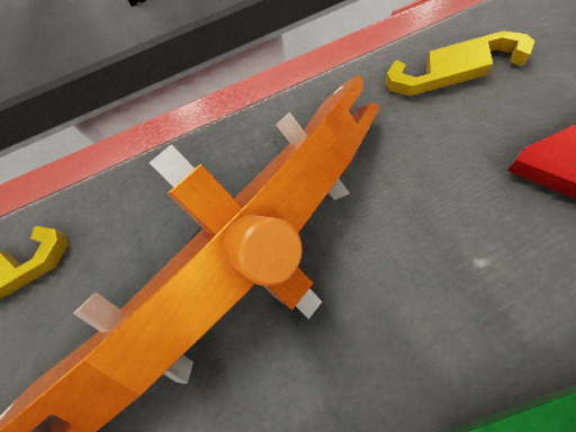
The range from the camera to the beam at 260,253 is 71 millimeters.
The camera is separated from the link at 48,254 by 132 millimeters.
The surface at 349,207 lies at roughly 131 millimeters from the camera.
The direct distance between the surface at 242,173 and the link at 48,254 works out to 98 millimeters.
Weighing the surface at 169,3 against the surface at 397,285 for camera distance, the nearer is the surface at 397,285.
